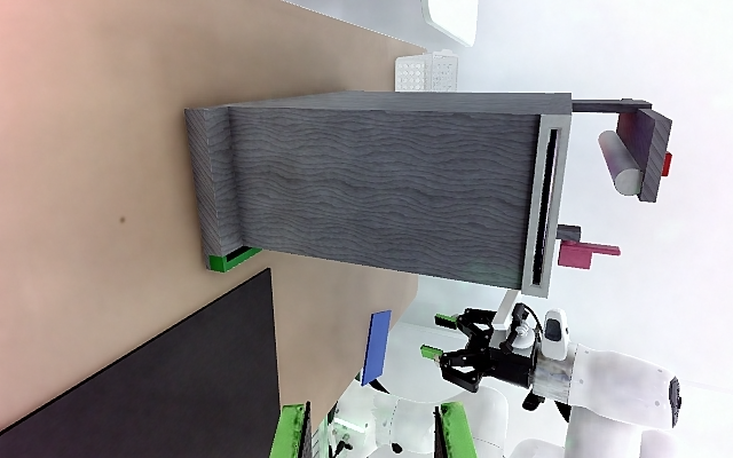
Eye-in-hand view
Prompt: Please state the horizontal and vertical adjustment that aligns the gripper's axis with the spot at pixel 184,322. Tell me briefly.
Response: Shift 16.4 cm left and 10.5 cm down.

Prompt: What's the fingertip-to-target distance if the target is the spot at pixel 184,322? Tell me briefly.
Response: 31.3 cm from the fingertips.

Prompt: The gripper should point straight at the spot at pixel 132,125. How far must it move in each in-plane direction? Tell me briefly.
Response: Move the gripper 17.6 cm left and 7.0 cm up.

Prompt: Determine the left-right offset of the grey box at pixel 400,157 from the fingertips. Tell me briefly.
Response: Best guess: 2.5 cm right.

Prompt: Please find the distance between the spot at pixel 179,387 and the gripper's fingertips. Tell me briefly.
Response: That's about 32.9 cm.

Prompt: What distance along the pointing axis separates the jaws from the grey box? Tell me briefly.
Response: Approx. 23.7 cm.

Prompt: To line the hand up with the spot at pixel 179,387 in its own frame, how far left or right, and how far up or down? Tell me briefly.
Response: Go 17.1 cm left and 16.2 cm down.

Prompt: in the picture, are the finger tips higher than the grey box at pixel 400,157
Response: No.

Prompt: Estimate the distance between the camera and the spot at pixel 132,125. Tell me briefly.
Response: Maybe 34.1 cm.

